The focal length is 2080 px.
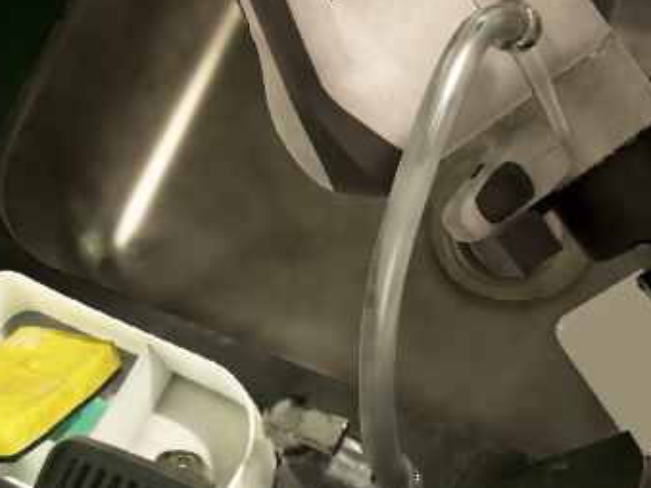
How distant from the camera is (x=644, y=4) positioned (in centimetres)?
128.1

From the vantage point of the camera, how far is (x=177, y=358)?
1093 millimetres

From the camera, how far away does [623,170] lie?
1.11m

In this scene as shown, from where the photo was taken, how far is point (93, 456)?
30.56 inches

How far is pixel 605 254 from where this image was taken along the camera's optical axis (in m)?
1.12

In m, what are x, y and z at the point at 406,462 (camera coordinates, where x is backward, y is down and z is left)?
(-1.020, 0.105, -0.038)

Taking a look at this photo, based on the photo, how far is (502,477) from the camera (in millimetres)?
1064

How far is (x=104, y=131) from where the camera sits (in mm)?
1326

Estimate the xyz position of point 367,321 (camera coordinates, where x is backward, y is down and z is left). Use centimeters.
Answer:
(-91.8, 3.4, -1.8)

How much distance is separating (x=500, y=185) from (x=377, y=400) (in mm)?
207

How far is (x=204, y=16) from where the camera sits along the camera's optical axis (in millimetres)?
1373

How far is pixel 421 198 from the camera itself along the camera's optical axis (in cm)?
90.2

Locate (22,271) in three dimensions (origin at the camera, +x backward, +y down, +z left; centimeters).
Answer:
(-118.1, 1.6, 17.3)
